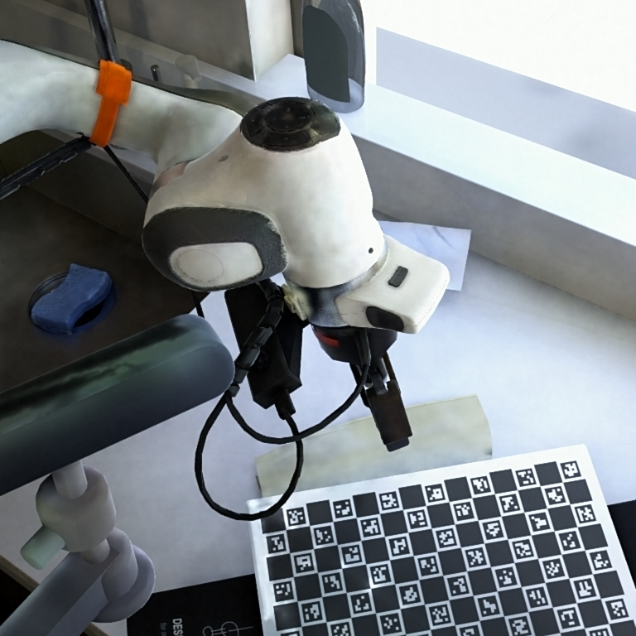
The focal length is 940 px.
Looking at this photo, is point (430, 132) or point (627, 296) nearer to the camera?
point (627, 296)

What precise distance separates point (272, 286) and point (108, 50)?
0.552 metres

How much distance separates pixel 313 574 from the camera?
764mm

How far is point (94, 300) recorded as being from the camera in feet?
4.339

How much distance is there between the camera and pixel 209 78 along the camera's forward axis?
1.200 metres

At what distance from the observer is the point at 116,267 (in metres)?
1.372

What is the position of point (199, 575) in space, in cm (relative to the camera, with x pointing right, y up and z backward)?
(-10.8, -23.6, -85.6)

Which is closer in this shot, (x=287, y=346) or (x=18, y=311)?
(x=287, y=346)

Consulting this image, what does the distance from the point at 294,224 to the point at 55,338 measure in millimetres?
703

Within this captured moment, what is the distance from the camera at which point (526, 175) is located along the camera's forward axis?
41.18 inches

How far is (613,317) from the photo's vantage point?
1039mm

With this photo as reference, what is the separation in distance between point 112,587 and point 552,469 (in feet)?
1.493

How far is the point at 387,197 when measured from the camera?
3.756ft

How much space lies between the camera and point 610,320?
1.036m

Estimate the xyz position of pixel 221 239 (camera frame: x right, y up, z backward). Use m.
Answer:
(-0.070, 0.057, -0.678)

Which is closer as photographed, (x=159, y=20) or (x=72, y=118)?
(x=72, y=118)

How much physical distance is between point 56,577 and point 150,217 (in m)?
0.312
